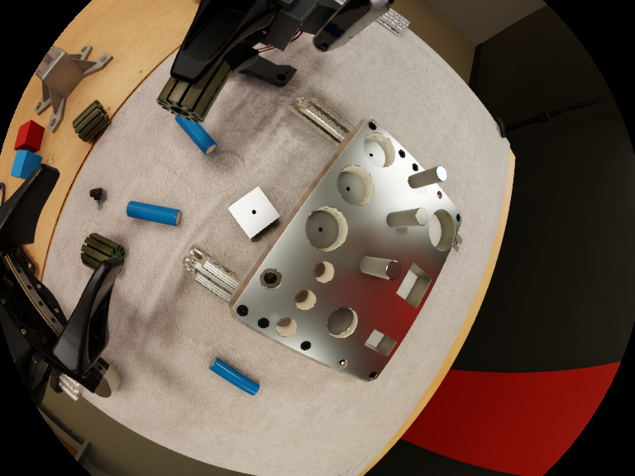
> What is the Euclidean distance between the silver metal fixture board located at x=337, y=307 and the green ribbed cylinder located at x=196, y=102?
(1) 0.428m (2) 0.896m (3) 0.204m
(3) 0.204m
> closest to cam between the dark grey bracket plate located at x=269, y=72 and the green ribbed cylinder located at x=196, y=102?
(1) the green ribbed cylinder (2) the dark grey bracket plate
(1) the green ribbed cylinder
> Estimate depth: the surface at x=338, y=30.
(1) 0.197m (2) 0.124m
(2) 0.124m
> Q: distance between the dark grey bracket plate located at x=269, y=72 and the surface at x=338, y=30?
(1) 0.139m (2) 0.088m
(1) 0.139m
